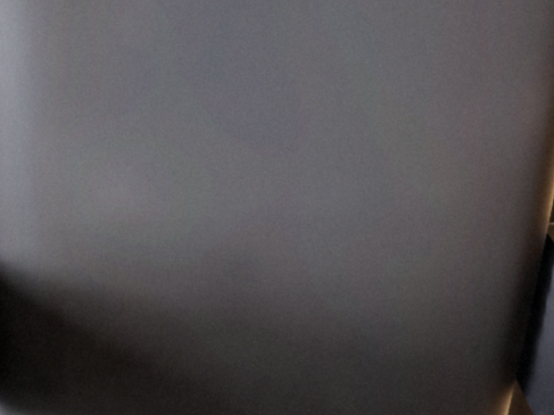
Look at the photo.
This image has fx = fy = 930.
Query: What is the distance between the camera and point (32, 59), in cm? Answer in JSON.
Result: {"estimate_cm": 9.3}
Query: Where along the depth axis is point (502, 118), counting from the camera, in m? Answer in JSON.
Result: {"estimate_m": 0.097}
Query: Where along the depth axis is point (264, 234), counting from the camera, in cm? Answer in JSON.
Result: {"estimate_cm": 10.0}
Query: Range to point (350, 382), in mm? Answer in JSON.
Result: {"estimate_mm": 108}
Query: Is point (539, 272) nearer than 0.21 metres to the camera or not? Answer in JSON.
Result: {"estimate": true}
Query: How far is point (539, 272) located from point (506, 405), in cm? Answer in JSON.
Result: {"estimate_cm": 1.7}
